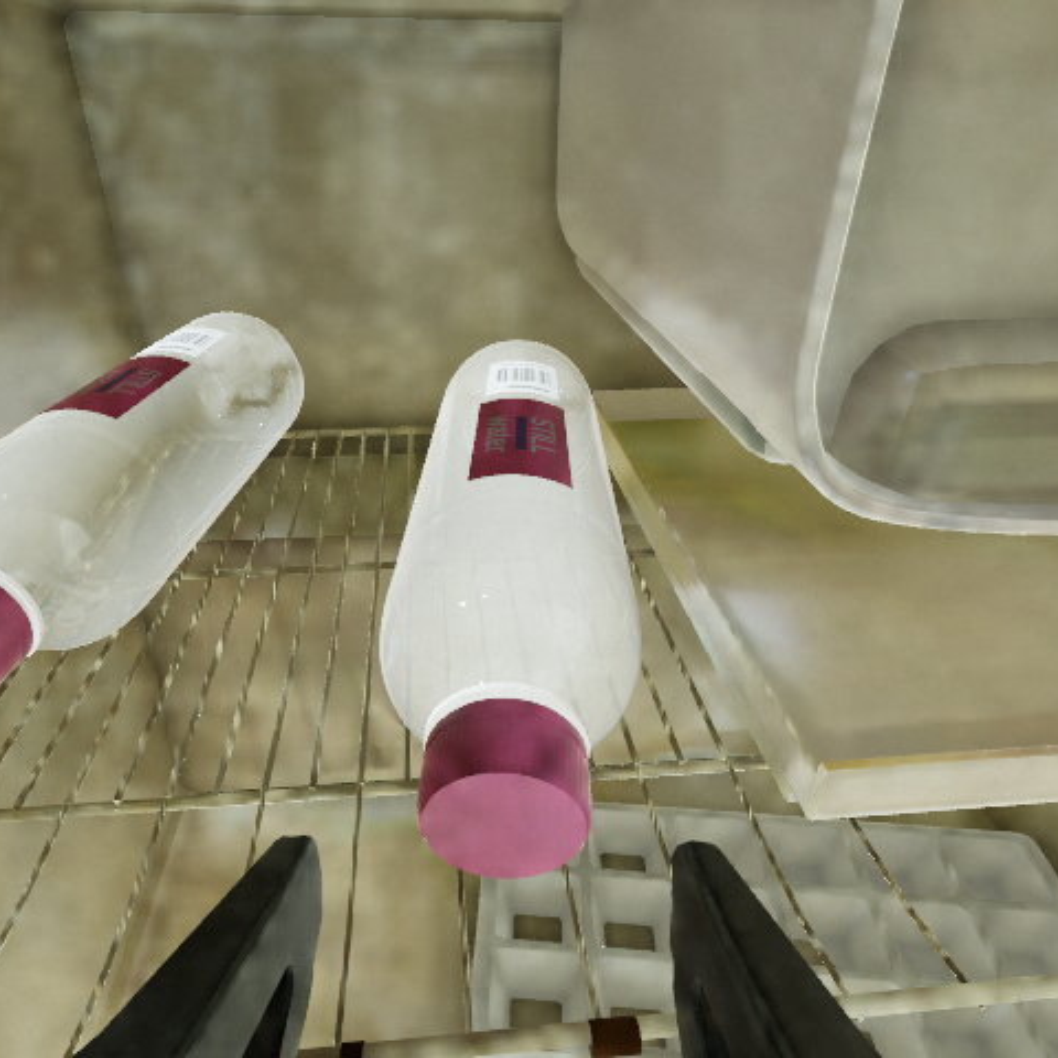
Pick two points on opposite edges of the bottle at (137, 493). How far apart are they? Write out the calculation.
True size: about 5.6 cm
Opposite edges: (51, 407), (191, 547)
Size in the image = sqrt((191 - 51)^2 + (547 - 407)^2) = 198 px
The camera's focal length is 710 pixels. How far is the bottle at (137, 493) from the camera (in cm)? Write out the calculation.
Depth = focal length * true size / size in the image = 710 * 5.6 / 198 = 20.1 cm
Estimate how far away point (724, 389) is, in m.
0.15
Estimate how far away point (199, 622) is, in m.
0.33
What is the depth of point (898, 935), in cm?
30.5
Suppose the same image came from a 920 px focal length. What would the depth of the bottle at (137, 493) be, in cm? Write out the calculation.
Depth = focal length * true size / size in the image = 920 * 5.6 / 198 = 26.0 cm
